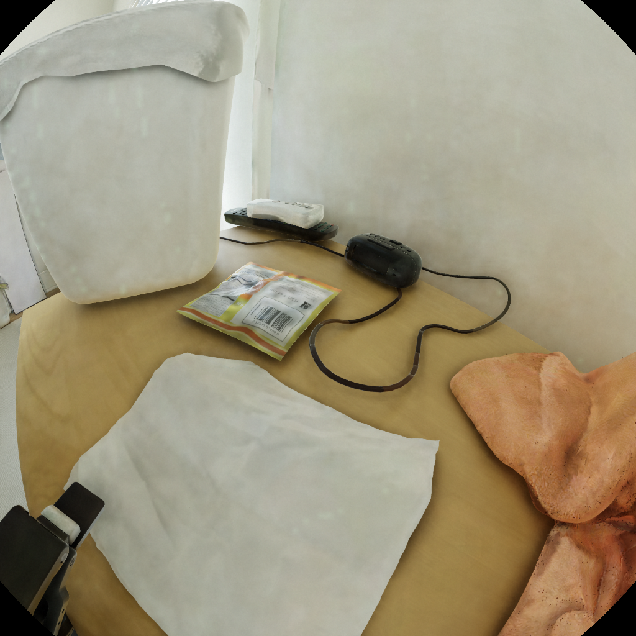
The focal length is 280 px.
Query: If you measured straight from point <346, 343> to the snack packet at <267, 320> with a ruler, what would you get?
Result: 7.3 centimetres
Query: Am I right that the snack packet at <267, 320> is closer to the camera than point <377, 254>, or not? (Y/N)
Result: Y
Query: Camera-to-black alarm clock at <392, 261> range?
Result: 32.1 centimetres
